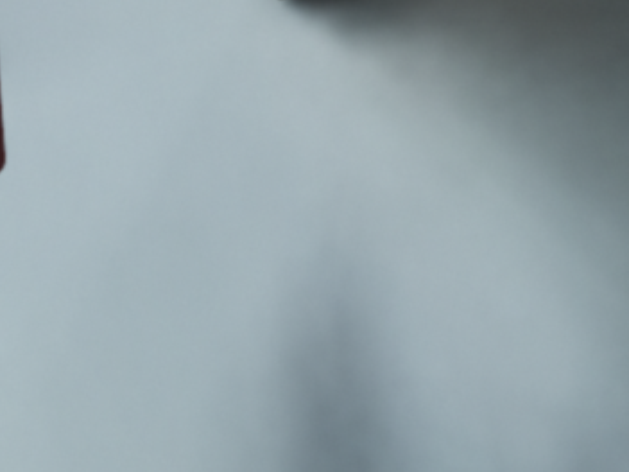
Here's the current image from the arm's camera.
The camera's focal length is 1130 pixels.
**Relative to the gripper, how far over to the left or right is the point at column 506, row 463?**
From here, 20 mm to the right.

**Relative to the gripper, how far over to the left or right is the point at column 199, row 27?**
From here, 52 mm to the left.

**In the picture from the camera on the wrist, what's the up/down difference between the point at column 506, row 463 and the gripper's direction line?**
Around 122 mm down, I think.

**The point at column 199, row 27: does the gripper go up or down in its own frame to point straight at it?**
Move the gripper down.

